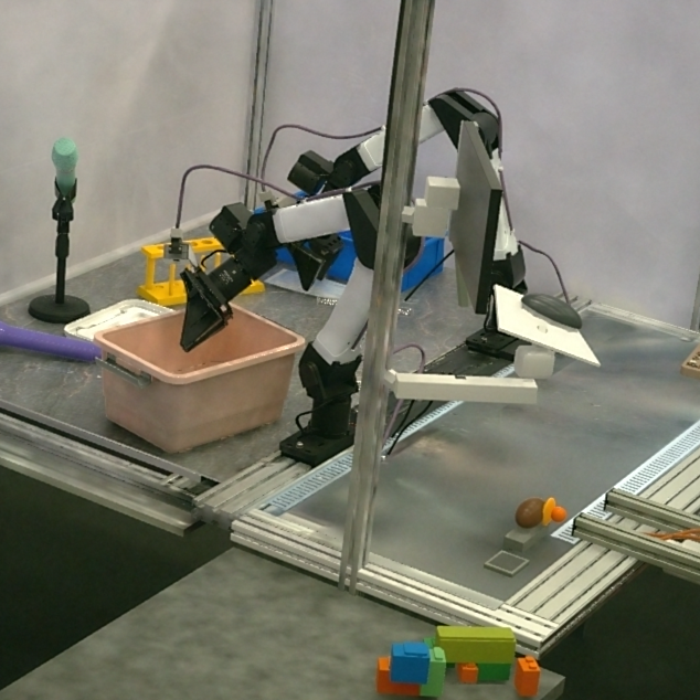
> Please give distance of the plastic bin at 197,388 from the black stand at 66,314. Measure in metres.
0.57 meters
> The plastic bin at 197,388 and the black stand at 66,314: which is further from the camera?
the black stand
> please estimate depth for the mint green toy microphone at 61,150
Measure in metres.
3.58 meters
